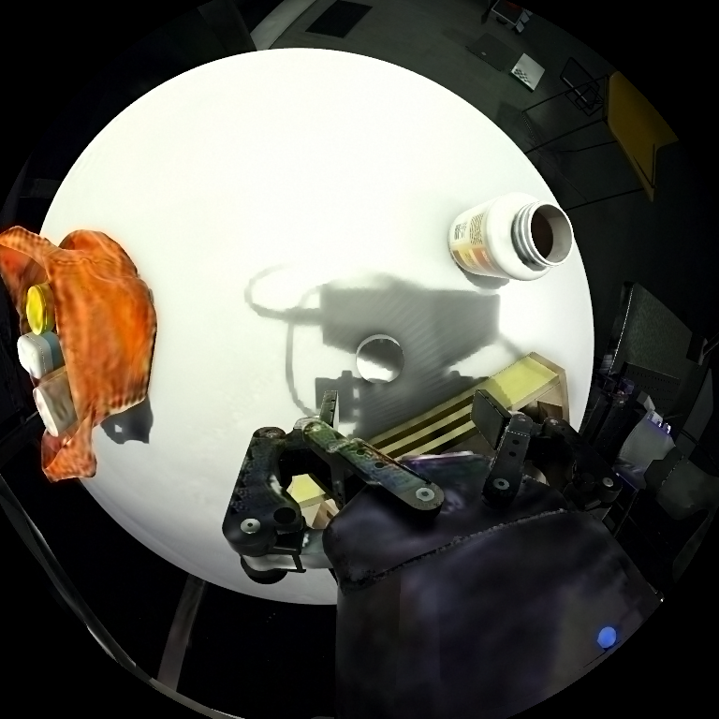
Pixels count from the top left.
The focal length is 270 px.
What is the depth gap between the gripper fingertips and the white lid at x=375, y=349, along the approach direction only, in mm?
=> Around 50 mm.
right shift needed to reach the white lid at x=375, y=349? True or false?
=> False.
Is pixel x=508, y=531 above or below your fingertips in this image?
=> Below.
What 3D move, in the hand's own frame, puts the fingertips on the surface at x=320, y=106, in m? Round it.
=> Left by 0.06 m, up by 0.23 m, forward by 0.05 m.
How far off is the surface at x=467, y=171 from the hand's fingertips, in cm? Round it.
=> Around 19 cm.
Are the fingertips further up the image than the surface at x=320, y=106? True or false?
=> False.
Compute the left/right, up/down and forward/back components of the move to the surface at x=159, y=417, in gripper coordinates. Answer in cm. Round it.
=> Left by 26 cm, down by 6 cm, forward by 6 cm.
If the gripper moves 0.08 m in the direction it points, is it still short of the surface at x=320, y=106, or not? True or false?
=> False.
